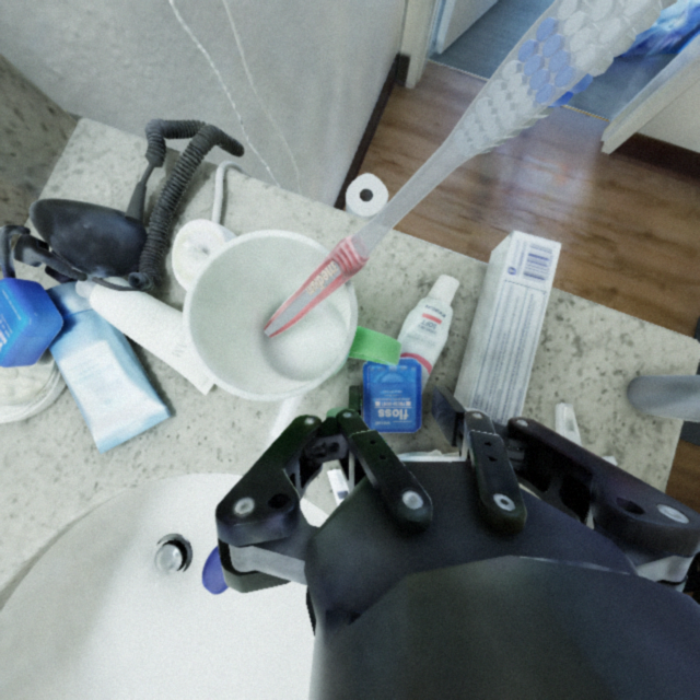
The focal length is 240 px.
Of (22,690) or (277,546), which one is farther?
(22,690)

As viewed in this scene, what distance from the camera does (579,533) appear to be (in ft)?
0.21

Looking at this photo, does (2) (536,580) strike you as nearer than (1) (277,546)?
Yes

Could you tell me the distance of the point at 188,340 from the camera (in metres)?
0.10

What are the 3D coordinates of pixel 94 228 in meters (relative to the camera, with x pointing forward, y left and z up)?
(0.168, 0.178, 0.085)

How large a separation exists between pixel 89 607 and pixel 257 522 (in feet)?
1.44

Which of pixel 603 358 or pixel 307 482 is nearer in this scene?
pixel 307 482

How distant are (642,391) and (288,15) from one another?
28.10 inches

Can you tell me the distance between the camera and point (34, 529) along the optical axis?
7.09 inches

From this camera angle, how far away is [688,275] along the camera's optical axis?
3.487 feet

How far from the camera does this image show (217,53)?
0.32m

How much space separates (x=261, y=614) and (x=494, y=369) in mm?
391

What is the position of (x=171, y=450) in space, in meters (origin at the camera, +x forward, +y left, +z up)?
(0.184, 0.137, -0.076)

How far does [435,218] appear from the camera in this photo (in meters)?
1.09

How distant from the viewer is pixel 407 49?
1.04m

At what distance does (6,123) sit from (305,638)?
0.55 m

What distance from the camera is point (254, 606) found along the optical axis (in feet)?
0.96
